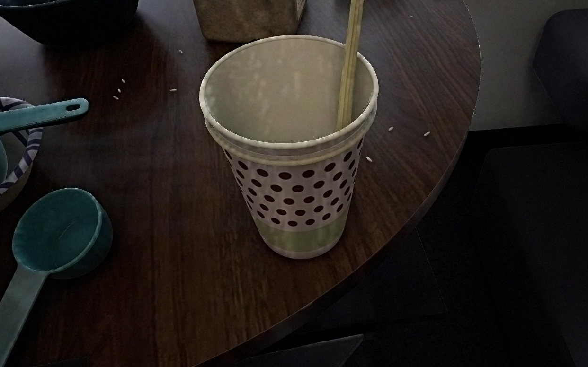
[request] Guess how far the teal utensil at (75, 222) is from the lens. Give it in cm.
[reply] approximately 33.3 centimetres
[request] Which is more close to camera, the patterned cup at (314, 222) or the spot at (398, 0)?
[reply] the patterned cup at (314, 222)
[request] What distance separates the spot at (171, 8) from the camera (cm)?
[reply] approximately 54.3 centimetres
